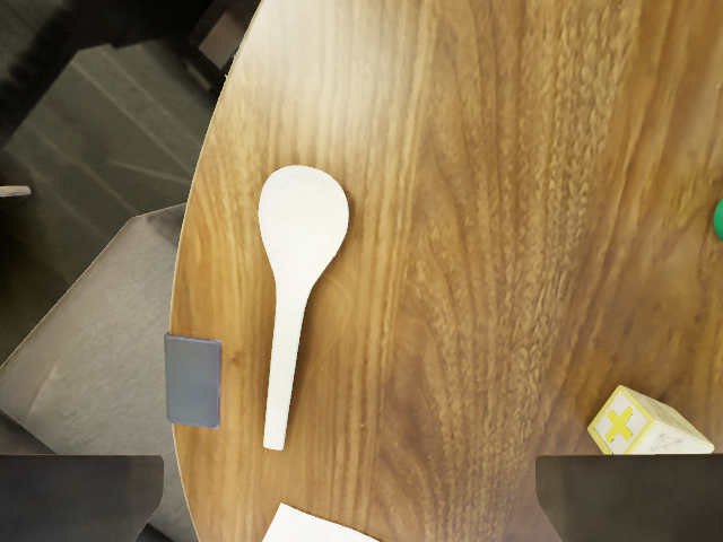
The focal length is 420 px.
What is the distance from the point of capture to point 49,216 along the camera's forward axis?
127.5cm

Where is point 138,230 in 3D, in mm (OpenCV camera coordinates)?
(-466, -84, 885)

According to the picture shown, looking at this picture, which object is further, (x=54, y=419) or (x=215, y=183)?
(x=54, y=419)

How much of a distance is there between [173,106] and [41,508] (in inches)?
51.00

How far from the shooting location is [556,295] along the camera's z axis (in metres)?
0.190

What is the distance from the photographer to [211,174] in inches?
7.11

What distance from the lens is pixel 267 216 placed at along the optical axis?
179 millimetres

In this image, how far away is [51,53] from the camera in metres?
1.145

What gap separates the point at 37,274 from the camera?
1331 mm

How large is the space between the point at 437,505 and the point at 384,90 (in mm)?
210

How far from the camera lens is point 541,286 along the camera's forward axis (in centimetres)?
18.9

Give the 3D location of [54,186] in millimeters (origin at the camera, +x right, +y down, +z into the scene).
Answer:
(-904, -248, 1249)

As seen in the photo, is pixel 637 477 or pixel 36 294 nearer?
pixel 637 477

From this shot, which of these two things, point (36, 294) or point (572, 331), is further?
point (36, 294)

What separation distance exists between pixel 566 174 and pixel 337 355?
129 millimetres

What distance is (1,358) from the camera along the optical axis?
1.425 metres

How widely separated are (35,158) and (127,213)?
29.4cm
